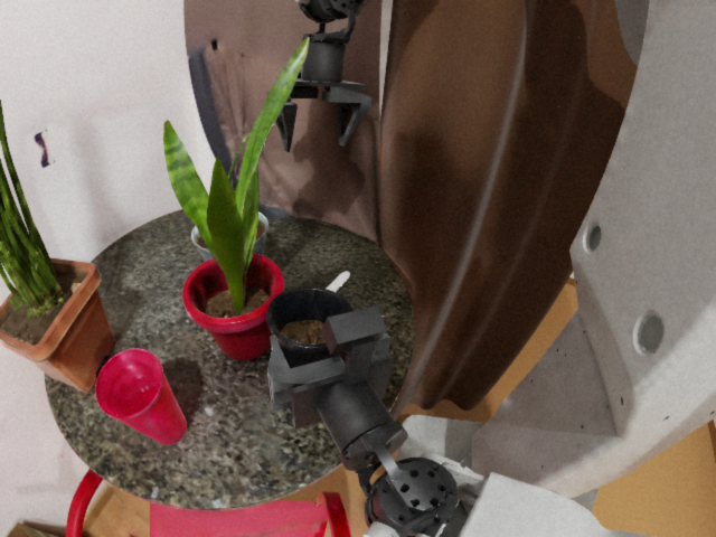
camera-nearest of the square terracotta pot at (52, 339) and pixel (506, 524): pixel (506, 524)
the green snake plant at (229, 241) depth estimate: 12.3 inches
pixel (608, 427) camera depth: 8.3 inches
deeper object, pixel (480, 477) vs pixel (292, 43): pixel (292, 43)
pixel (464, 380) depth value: 40.7 inches
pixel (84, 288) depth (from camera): 12.5 inches
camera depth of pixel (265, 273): 17.7 inches
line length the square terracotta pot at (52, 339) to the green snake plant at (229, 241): 11.0 inches
